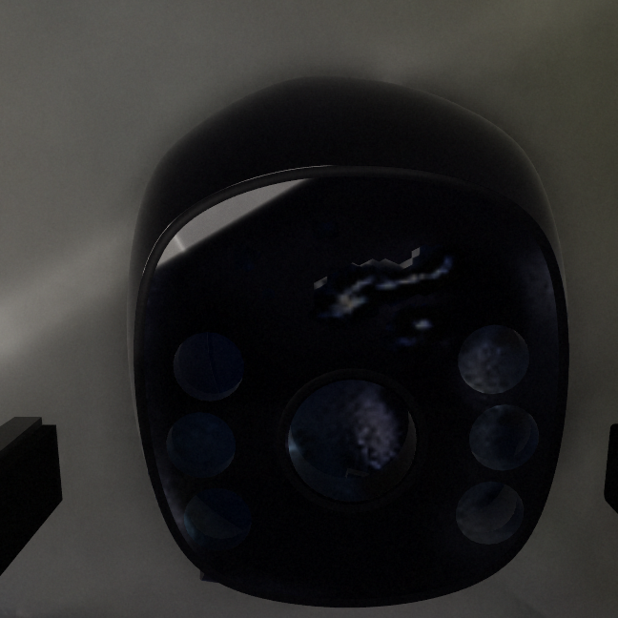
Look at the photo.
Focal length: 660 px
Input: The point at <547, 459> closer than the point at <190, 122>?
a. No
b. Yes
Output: b.
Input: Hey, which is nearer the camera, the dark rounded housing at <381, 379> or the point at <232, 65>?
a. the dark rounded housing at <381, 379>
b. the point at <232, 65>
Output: a.
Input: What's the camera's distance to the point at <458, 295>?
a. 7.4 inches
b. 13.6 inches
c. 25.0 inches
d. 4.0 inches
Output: d.
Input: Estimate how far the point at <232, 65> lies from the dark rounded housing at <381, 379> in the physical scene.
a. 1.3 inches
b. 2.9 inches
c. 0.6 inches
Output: b.
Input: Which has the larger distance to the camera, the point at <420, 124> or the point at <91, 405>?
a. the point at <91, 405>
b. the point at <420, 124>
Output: a.
